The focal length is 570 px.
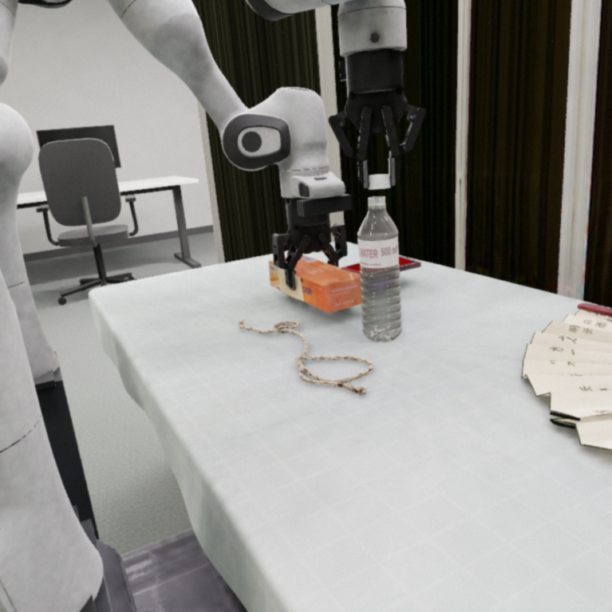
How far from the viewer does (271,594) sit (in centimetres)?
42.2

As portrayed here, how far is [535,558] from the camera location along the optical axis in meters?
0.419

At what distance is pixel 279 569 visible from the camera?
0.431 metres

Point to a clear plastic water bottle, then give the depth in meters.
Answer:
(380,326), 0.836 meters

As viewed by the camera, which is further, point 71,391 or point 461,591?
point 71,391

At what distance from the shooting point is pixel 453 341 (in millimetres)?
836

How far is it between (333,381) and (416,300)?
1.208 ft

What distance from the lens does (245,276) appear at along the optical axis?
131.8 centimetres

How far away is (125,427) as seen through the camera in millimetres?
2228

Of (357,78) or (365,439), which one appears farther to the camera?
(357,78)

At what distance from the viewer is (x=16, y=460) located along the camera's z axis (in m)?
0.363

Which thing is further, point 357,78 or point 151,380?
point 151,380

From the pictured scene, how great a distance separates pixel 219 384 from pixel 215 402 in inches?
2.12

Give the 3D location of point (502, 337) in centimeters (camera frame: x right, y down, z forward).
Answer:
(28.9, 4.7, 83.2)

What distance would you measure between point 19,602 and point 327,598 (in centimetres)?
20.2

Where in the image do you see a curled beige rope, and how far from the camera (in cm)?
(298, 361), 78.3 cm

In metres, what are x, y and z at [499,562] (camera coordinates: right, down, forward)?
(0.143, 0.190, 0.419)

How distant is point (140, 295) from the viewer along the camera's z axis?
1232 mm

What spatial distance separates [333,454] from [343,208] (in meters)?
0.490
